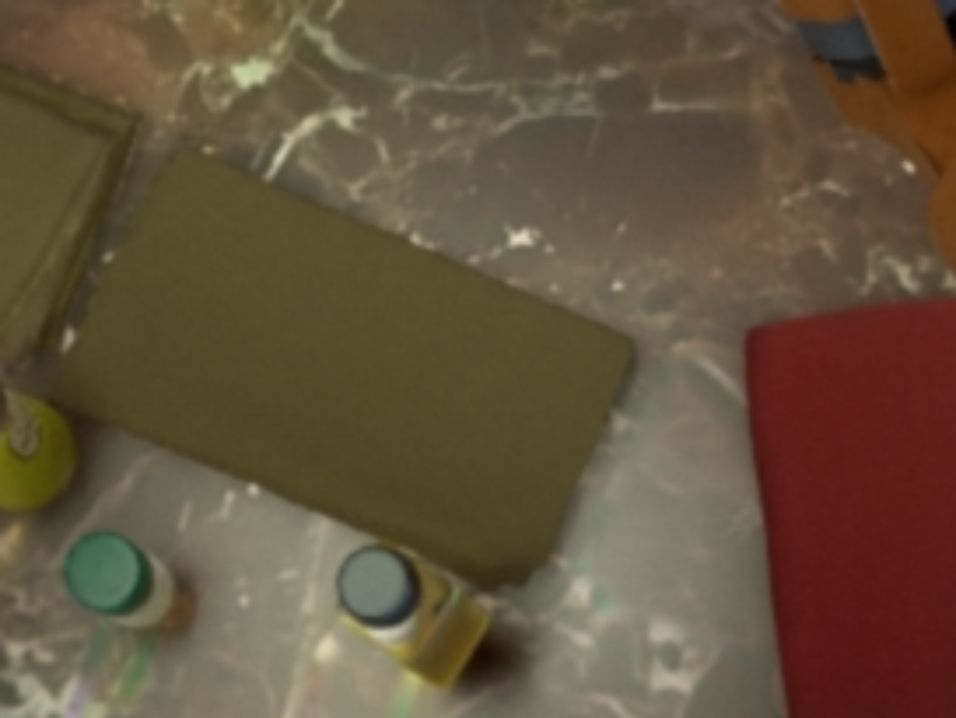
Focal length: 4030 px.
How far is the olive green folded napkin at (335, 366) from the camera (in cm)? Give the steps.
Physical size ≈ 25.0 cm
Edges: (106, 266), (581, 473)
Size in pixels = √((581 − 106)² + (473 − 266)²) = 518 px
Distance from the camera = focal length × physical size ÷ size in pixels = 4030 × 25.0 ÷ 518 = 194.5 cm
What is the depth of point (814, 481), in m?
1.867
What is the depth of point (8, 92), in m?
1.965
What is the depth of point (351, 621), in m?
1.750
